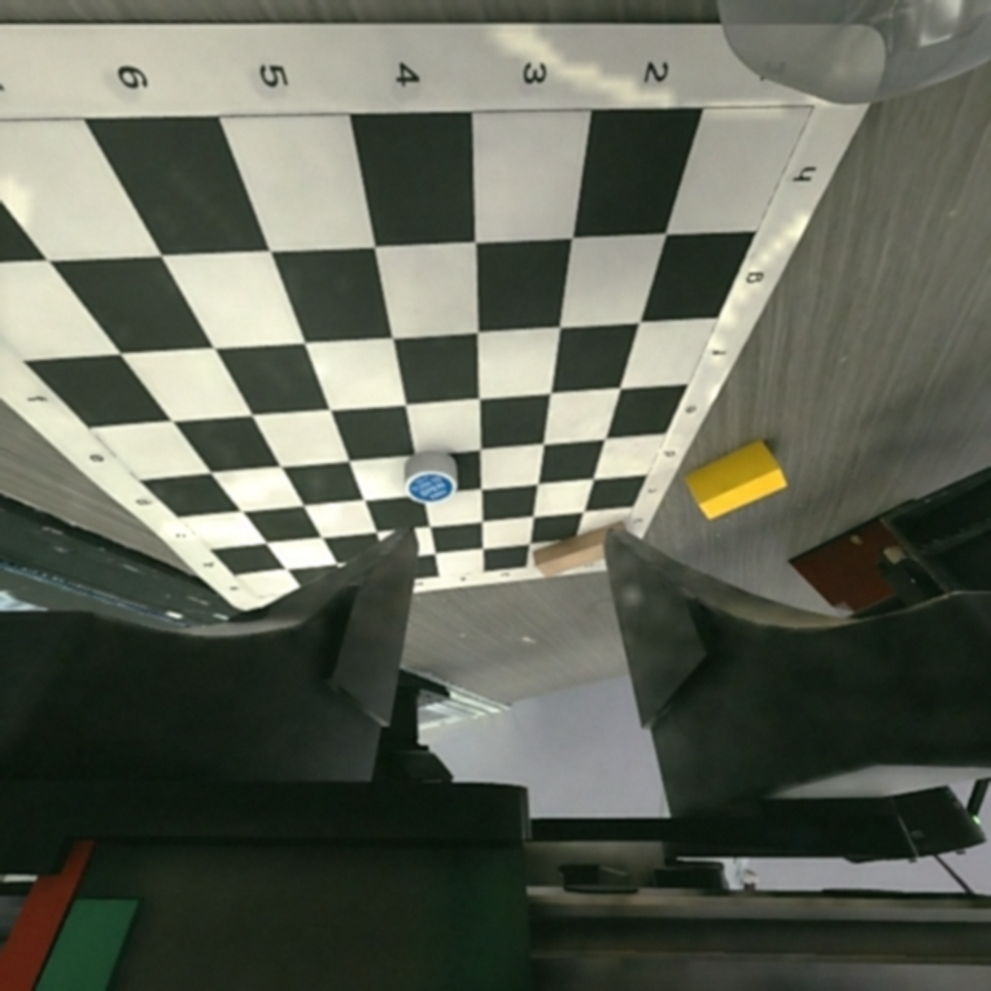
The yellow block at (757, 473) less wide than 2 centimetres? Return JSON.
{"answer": false}

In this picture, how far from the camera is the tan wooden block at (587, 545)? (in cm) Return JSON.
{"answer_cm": 32.8}

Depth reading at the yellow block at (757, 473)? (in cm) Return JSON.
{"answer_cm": 26.7}

